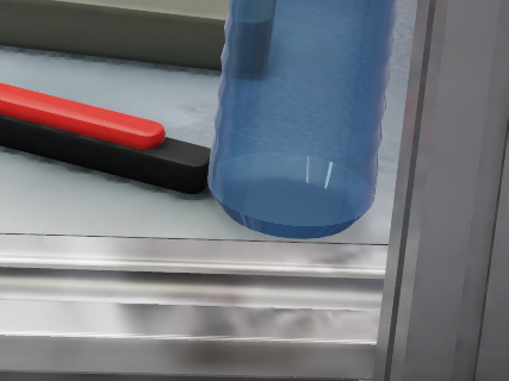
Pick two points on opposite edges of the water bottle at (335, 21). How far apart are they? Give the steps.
Actual size ≈ 5.8 cm
Edges: (229, 10), (394, 28)
Apparent size = √((394 − 229)² + (28 − 10)²) = 166 px
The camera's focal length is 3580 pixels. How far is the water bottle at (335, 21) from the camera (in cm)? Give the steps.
Depth = focal length × actual size / apparent size = 3580 × 5.8 / 166 = 125.1 cm
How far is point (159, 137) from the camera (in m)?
1.293
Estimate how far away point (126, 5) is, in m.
1.386
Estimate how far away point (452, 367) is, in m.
1.147
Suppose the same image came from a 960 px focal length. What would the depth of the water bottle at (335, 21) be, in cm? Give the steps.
Depth = focal length × actual size / apparent size = 960 × 5.8 / 166 = 33.5 cm
